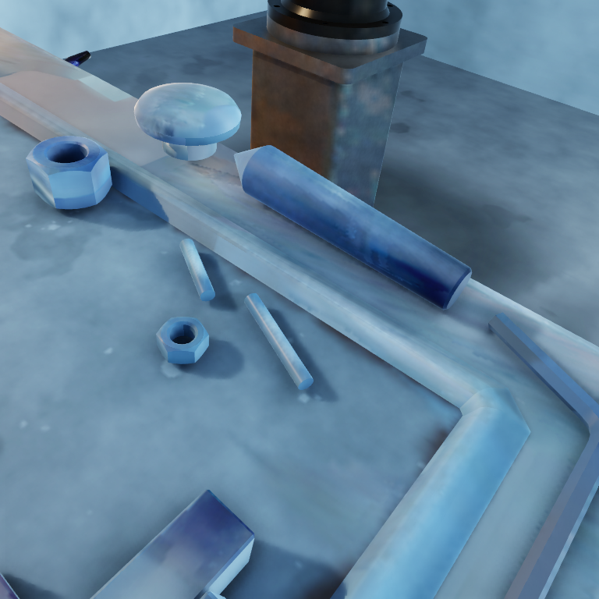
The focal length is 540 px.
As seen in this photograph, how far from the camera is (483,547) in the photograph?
0.423 feet

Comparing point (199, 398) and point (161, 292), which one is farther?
point (161, 292)

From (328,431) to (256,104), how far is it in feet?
1.665

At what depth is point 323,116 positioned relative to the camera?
53.5 cm

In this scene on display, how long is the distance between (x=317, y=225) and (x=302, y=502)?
3.84 inches

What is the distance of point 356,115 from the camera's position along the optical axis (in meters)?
0.551

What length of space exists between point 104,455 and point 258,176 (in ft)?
0.368

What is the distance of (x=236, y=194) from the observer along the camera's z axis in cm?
21.8

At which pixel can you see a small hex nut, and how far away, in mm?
(177, 326), 157 mm

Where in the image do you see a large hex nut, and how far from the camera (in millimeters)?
(86, 168), 188 millimeters

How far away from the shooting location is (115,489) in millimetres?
128

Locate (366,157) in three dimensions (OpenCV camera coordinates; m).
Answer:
(0.076, -0.162, 0.613)

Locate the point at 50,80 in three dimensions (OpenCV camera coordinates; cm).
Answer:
(-12.3, -10.8, 26.6)

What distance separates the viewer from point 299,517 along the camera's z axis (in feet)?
0.422

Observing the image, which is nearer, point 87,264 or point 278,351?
point 278,351

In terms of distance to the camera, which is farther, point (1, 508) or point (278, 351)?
point (278, 351)

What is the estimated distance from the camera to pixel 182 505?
127 mm

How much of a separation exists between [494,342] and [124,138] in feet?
0.577

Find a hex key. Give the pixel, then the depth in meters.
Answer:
[564, 530], 0.127 meters

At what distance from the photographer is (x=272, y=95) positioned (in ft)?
1.852
